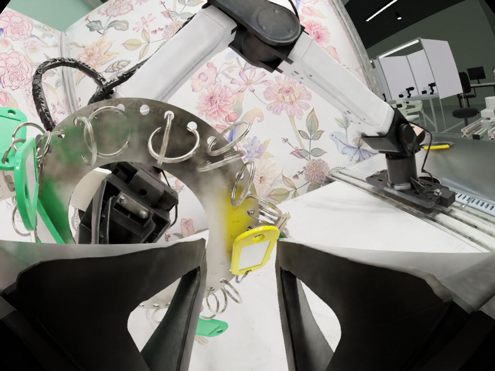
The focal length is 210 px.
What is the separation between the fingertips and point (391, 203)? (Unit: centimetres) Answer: 38.1cm.
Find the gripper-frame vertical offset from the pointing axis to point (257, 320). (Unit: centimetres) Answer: Down by 15.9cm.
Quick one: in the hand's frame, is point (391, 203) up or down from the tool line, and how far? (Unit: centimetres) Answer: Down by 5.4cm.
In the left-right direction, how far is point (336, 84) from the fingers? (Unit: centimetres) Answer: Right by 12.7cm.
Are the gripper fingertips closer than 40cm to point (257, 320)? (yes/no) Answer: Yes.
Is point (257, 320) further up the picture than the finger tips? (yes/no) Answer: No.
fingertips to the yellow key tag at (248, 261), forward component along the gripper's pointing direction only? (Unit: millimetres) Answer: 20mm.
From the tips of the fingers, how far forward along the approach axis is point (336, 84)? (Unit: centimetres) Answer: 19.3cm.
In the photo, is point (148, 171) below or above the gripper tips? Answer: Above.
